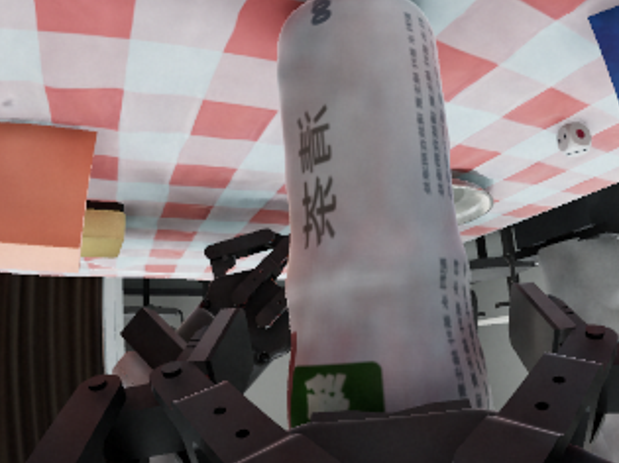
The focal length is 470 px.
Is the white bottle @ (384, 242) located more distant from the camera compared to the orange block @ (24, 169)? no
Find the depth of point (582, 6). 0.156 m
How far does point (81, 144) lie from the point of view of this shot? 0.239 m
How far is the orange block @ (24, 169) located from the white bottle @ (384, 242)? 0.203 m
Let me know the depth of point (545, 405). 0.067 m
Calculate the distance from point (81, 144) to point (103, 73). 0.059 m
